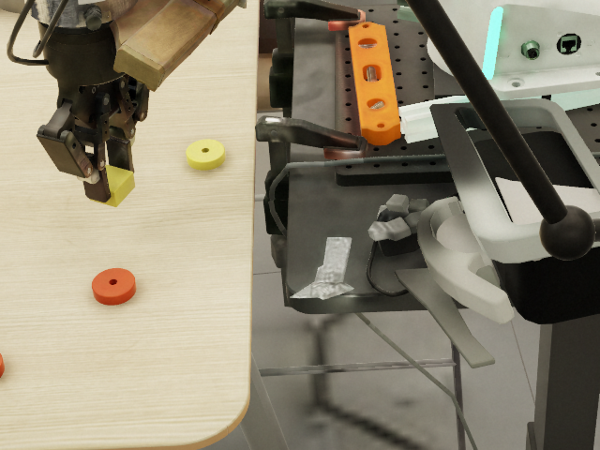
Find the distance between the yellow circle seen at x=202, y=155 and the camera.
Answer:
1.24m.
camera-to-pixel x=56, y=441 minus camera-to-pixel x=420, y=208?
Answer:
-0.16m.
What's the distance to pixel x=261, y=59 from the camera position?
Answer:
1.86m.
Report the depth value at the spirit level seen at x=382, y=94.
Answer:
1.29m.
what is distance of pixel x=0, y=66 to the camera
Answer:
1.40m.
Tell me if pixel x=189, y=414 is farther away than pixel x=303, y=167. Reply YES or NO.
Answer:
NO.
